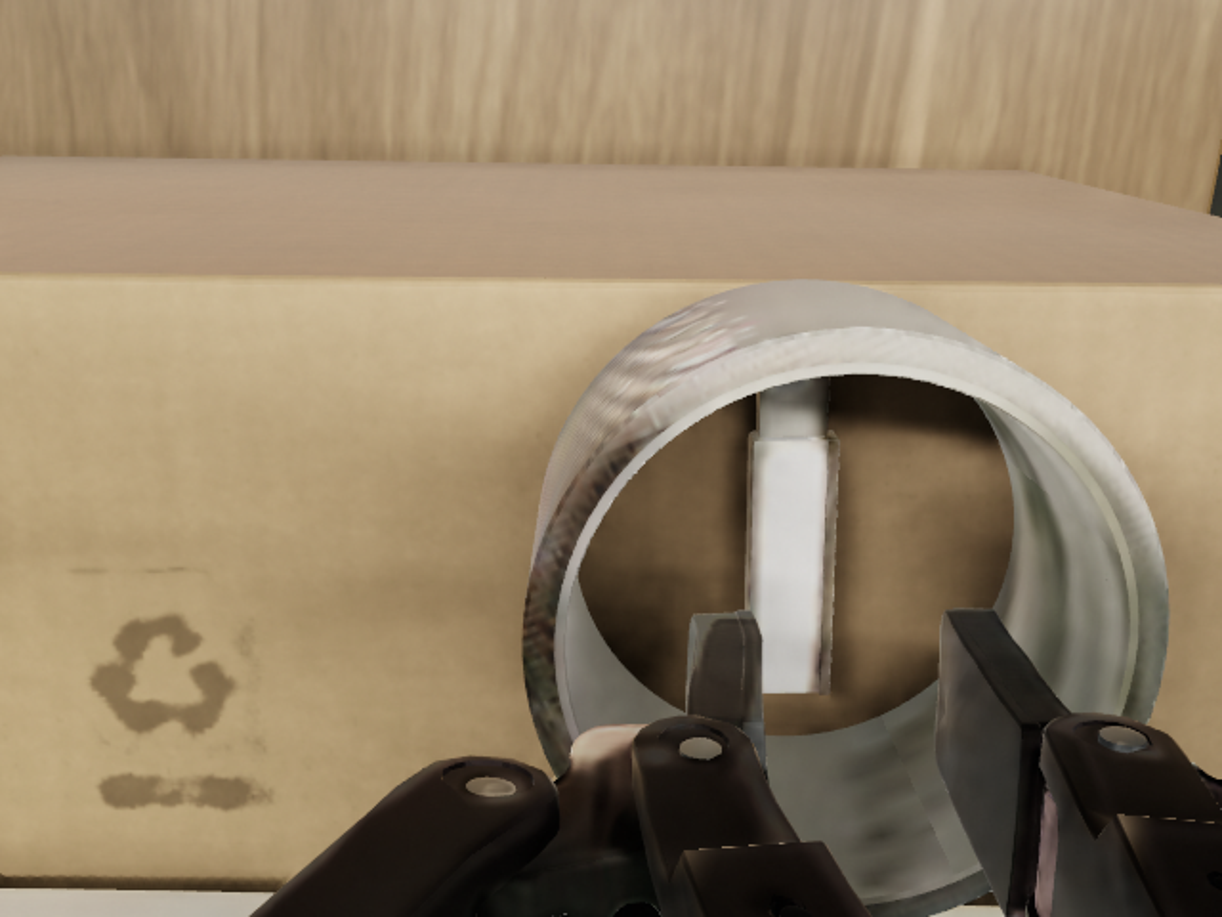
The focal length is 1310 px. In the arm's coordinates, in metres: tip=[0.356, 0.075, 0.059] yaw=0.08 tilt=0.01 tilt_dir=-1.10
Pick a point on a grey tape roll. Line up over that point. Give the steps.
Grey tape roll: pixel (1114, 656)
Going straight down, the gripper lands at: (775, 535)
Offset right in the picture ≈ 0.042 m
Offset up in the picture ≈ -0.005 m
Picture right, in the arm's axes = (cos(yaw), sin(yaw)) = (cos(0.08), sin(0.08)) = (0.997, 0.080)
Picture up, in the arm's axes = (-sin(yaw), cos(yaw)) = (-0.080, 0.997)
Move = offset right × picture right + offset up × picture up = 0.042 × (0.997, 0.080) + (-0.005) × (-0.080, 0.997) = (0.042, -0.002) m
Goal = tip + move = (0.356, 0.075) + (0.042, -0.002) = (0.398, 0.073) m
Distance to move = √(0.042² + (-0.002)²) = 0.042 m
Lined up before the move (within 0.02 m)? 0.042 ≥ 0.02, so no
